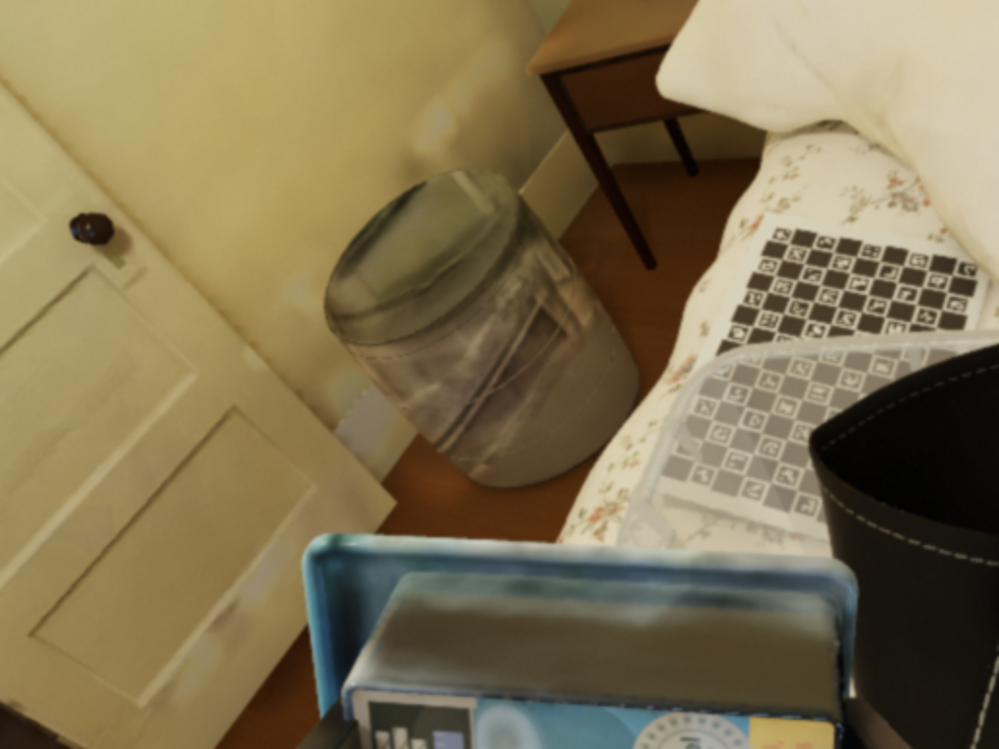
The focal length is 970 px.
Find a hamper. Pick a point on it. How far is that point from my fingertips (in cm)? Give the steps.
Where the fingertips would meet: pixel (600, 731), depth ≈ 18.6 cm
Hamper: pixel (419, 317), depth ≈ 211.4 cm
Forward = object depth - fingertip depth = 211.4 - 18.6 = 192.8 cm
Right of the fingertips ≈ -37.4 cm
Down from the fingertips ≈ -20.0 cm
Straight-line distance = √(forward² + right² + down²) = √(192.8² + (-37.4)² + (-20.0)²) = 197.4 cm
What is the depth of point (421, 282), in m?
2.092
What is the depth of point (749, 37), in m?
1.033
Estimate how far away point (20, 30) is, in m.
1.577
